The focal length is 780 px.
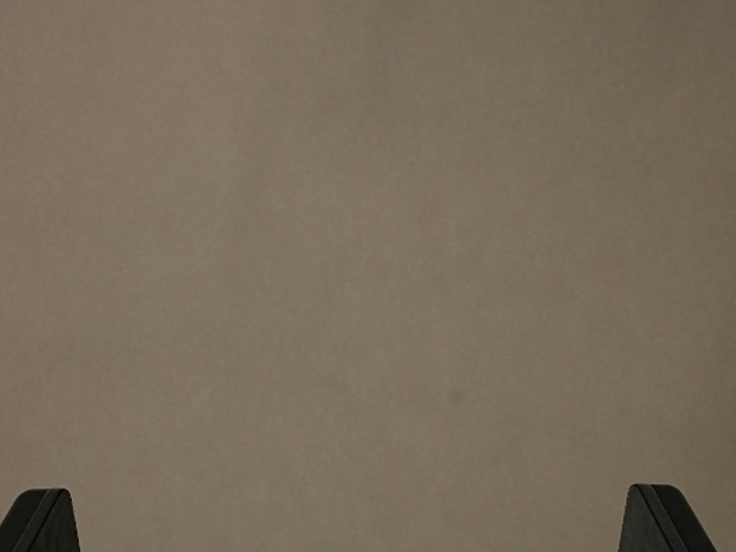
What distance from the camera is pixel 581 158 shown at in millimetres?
254

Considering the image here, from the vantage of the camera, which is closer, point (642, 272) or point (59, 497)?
point (59, 497)

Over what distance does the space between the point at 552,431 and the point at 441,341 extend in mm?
48

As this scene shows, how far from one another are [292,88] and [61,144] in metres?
0.08

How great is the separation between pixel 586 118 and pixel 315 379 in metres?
0.12

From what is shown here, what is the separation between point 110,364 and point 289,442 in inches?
2.55

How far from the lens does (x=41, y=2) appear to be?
248mm

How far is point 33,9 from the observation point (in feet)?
0.81

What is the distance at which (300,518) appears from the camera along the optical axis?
263mm

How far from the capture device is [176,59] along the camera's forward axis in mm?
250

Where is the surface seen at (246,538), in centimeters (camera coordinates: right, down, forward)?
(-4.1, 8.8, 26.3)

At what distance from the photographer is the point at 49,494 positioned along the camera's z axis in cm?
10.6

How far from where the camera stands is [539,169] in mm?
255

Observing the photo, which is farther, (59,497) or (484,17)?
(484,17)

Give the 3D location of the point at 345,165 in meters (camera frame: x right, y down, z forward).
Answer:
(-0.007, -0.036, 0.254)

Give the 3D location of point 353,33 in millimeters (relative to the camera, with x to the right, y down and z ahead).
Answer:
(-5, -78, 250)

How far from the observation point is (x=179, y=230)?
0.26 meters

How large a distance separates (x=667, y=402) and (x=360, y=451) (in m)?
0.10

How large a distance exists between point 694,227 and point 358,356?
4.64 inches

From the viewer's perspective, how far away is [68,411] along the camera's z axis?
0.26 metres

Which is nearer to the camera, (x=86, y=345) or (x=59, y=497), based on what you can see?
(x=59, y=497)
